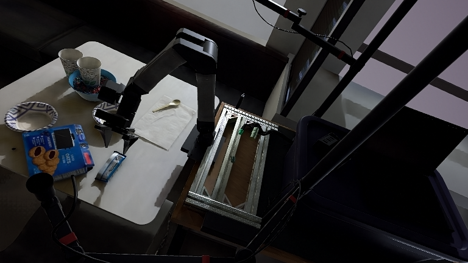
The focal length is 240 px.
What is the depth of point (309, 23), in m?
1.614
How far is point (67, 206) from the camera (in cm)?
102.6
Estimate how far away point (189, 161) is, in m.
1.886
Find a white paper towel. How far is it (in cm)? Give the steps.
Position in the image: (169, 127)
Edge pixels: (149, 110), (180, 133)
Apparent size = √((180 - 149)² + (133 - 110)²) = 39 px
Physical size ≈ 18.1 cm
Distance = focal length × physical size / apparent size = 240 × 18.1 / 39 = 111.4 cm
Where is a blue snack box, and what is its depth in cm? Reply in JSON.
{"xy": [49, 144], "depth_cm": 80.7}
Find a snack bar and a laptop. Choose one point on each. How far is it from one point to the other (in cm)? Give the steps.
Snack bar: pixel (108, 167), depth ≈ 84.6 cm
Laptop: pixel (418, 134), depth ≈ 82.9 cm
Gap across the image ≈ 107.9 cm
Depth gap = 84.6 - 82.9 = 1.7 cm
Total distance = √(gap across the image² + depth gap²) = √(107.9² + 1.7²) = 107.9 cm
